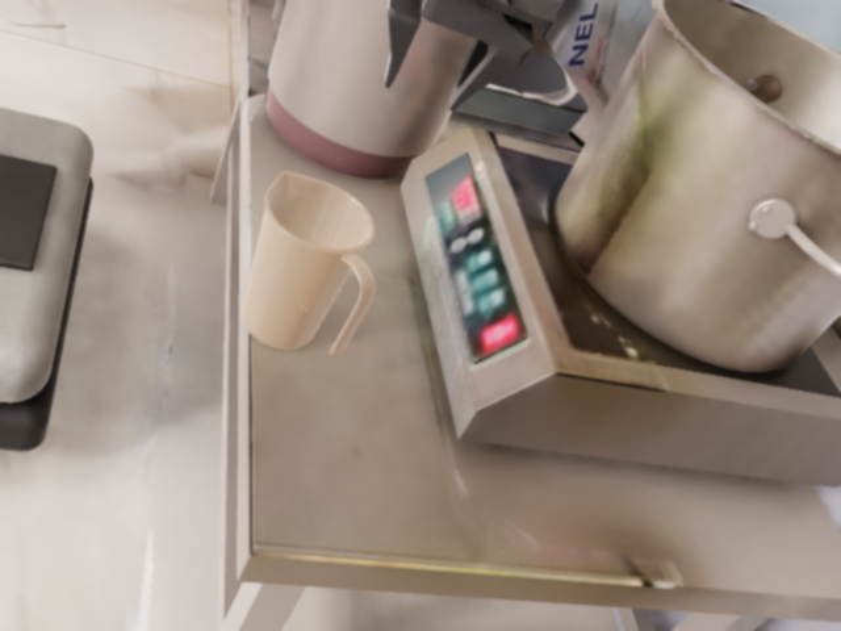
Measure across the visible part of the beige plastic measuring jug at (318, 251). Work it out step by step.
Physical size ≈ 14.3 cm
Opposite edges: (299, 346), (332, 184)
Size in pixels = √((332 − 299)² + (346 − 184)²) = 165 px
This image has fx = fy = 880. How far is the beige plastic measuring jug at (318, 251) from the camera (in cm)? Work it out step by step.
Depth = focal length × physical size / size in pixels = 880 × 14.3 / 165 = 76.3 cm
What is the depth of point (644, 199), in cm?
73.6
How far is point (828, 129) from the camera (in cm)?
89.9
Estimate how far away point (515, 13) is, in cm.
52.2
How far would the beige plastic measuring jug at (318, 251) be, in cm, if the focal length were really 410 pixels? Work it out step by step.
Depth = focal length × physical size / size in pixels = 410 × 14.3 / 165 = 35.5 cm
